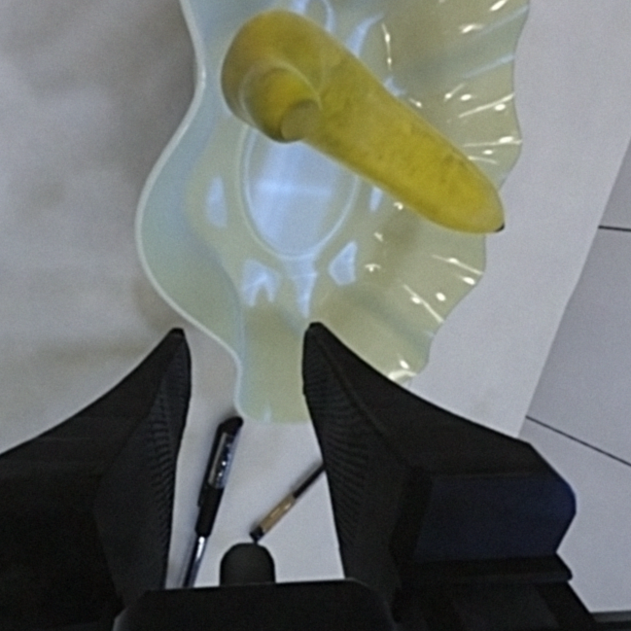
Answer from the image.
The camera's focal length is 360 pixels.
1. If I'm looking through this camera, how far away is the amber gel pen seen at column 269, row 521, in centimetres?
25.2 cm
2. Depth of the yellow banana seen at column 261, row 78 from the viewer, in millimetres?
71 mm
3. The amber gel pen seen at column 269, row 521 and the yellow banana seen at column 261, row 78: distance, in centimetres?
25.9 cm
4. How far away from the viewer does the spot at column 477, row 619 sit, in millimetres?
58 mm
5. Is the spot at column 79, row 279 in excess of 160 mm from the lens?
No
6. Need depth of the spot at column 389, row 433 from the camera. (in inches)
2.4 in
